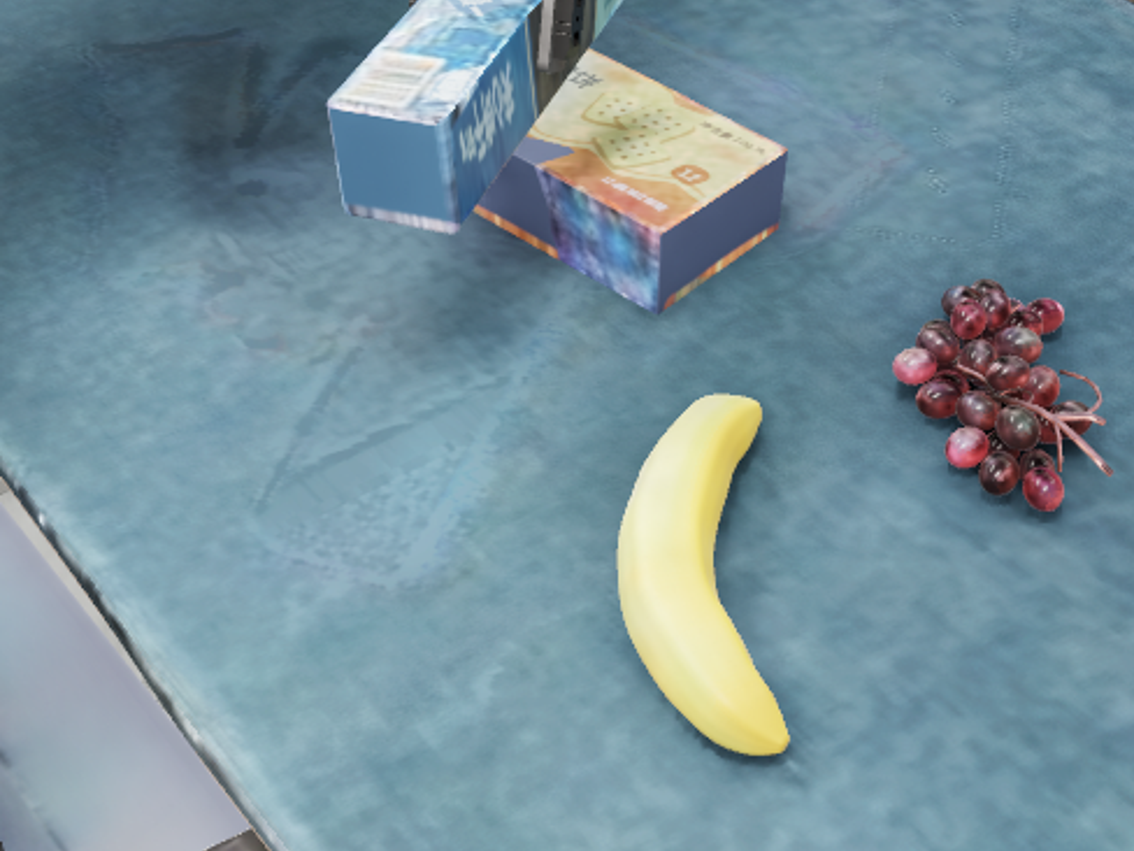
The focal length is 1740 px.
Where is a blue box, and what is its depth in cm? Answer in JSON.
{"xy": [468, 82], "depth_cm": 65.4}
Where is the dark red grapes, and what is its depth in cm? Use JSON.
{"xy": [965, 305], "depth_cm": 78.2}
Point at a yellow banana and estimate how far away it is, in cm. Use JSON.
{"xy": [700, 449], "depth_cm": 70.5}
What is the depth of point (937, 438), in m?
0.774
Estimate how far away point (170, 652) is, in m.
0.648
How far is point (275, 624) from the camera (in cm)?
66.2
